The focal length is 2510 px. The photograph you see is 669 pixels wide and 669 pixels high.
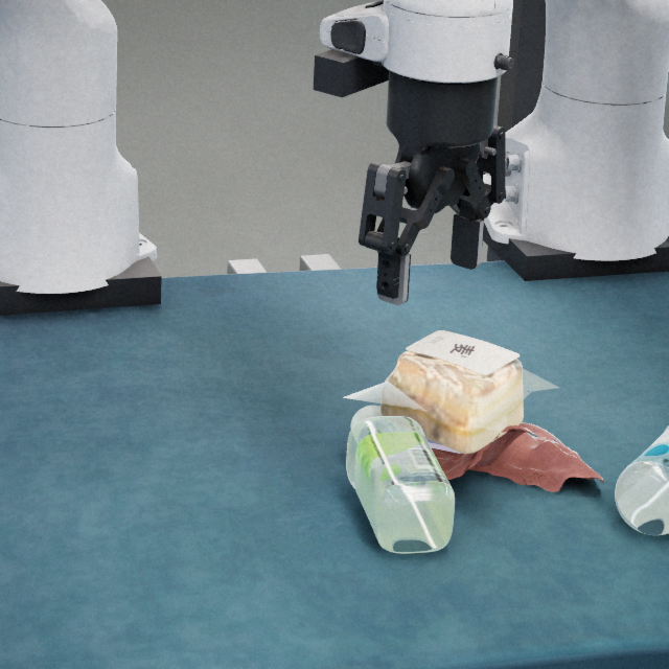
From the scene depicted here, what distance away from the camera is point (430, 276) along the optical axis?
7.271 feet

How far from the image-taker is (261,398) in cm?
196.0

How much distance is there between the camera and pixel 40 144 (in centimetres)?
204.1

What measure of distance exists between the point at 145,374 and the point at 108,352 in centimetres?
5.2

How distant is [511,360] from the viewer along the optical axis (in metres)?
1.809

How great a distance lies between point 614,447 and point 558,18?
448mm

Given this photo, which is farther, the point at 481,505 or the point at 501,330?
the point at 501,330

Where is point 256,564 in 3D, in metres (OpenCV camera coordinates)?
(-0.053, 0.157, 1.710)

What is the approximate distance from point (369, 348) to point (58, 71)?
33.8 centimetres

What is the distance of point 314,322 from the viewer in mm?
2106

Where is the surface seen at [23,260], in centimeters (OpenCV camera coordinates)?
(-25.7, -6.1, 207.2)

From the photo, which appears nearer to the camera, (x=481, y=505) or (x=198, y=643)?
(x=198, y=643)

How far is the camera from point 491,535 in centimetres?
176.8

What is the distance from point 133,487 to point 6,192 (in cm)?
36.4

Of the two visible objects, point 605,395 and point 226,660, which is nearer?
point 226,660

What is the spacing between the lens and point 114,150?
2.093m

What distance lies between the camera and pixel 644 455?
178.3 cm
